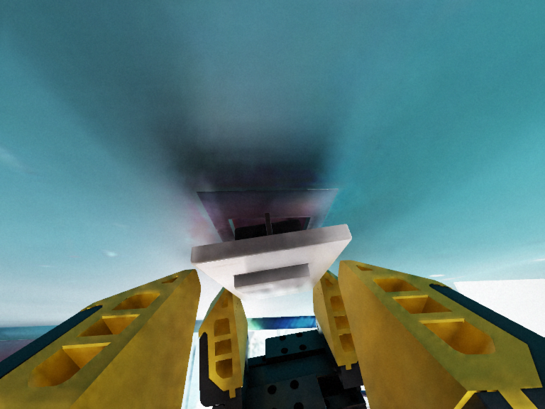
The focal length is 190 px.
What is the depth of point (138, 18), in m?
0.037
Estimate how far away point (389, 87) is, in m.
0.049
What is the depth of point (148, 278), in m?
0.202
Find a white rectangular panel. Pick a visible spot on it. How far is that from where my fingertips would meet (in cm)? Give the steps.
Where the fingertips would meet: at (269, 271), depth ≈ 9.4 cm
White rectangular panel: at (255, 275), depth ≈ 8.8 cm
Forward = object depth − fingertip depth = 8.8 − 9.4 = -0.6 cm
Right of the fingertips ≈ -0.6 cm
Down from the fingertips ≈ 0.0 cm
Straight-line distance = √(forward² + right² + down²) = √((-0.6)² + (-0.6)² + 0.0²) = 0.8 cm
